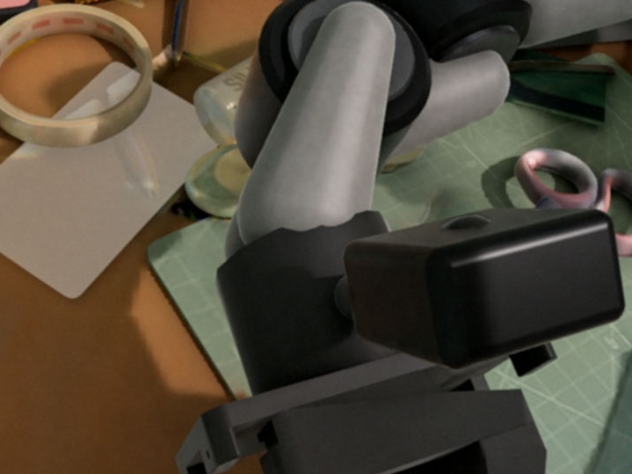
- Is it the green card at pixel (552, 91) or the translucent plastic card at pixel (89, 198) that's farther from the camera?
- the green card
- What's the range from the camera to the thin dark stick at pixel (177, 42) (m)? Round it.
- 0.45 m
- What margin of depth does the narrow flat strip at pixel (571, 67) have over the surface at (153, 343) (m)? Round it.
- 0.13 m
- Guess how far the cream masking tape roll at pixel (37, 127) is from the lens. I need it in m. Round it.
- 0.39 m
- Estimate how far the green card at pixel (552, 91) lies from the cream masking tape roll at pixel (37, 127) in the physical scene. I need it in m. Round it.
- 0.28 m
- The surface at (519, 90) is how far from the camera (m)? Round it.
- 0.48 m
